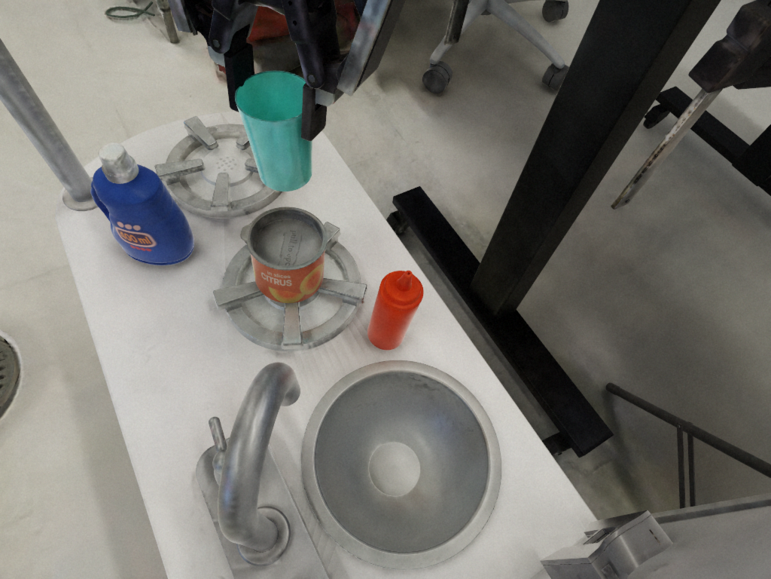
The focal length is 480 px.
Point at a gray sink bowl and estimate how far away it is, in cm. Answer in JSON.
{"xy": [370, 464], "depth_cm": 44.8}
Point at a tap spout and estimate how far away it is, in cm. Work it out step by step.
Position in the image: (265, 410)
Edges: (242, 544), (272, 363)
Apparent size = √((272 − 242)² + (544 − 363)²) = 183 px
True size ≈ 9.4 cm
Depth = focal length × true size ÷ apparent size = 480 × 9.4 ÷ 183 = 24.7 cm
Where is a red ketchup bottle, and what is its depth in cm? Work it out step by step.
Position in the image: (391, 329)
Edges: (371, 315), (407, 329)
Apparent size = √((407 − 371)² + (329 − 315)²) = 39 px
True size ≈ 3.4 cm
Depth = focal length × true size ÷ apparent size = 480 × 3.4 ÷ 39 = 41.8 cm
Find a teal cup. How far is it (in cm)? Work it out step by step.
Position in the image: (265, 126)
Edges: (267, 71), (281, 191)
Apparent size = √((281 − 267)² + (191 − 71)²) = 121 px
True size ≈ 7.9 cm
Depth = focal length × true size ÷ apparent size = 480 × 7.9 ÷ 121 = 31.3 cm
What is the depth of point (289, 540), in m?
0.339
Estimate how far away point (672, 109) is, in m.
1.264
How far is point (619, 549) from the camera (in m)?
0.255
